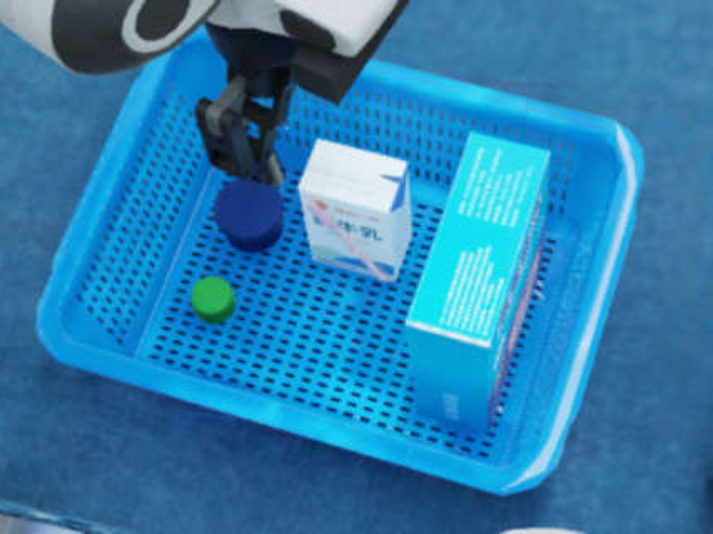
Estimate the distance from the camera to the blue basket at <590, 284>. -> 39.4 in.
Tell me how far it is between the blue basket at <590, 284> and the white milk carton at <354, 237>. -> 6.6 in.
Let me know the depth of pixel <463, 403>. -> 40.4 in.
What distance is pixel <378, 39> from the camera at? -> 33.2 in.
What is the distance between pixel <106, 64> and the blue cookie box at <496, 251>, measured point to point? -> 12.1 in.
